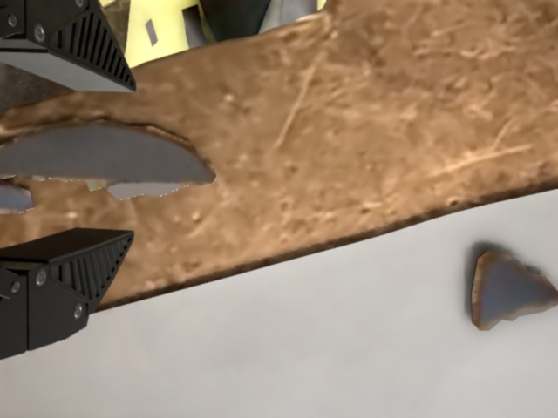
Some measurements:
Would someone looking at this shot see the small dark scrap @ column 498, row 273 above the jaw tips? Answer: No.
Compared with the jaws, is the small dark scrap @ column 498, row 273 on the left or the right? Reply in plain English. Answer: In this image, the small dark scrap @ column 498, row 273 sits on the gripper's right.
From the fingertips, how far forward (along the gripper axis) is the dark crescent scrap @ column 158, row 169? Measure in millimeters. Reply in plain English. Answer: Moving straight along its axis, the tool tip reaches the level of the dark crescent scrap @ column 158, row 169 after 24 mm.
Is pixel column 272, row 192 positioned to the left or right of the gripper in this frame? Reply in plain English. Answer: With the gripper as reference, pixel column 272, row 192 sits to the right.
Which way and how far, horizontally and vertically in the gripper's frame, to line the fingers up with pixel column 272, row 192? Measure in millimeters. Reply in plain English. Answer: The in-plane displacement from the gripper axis to pixel column 272, row 192 amounts to 72 mm to the right and 16 mm down.
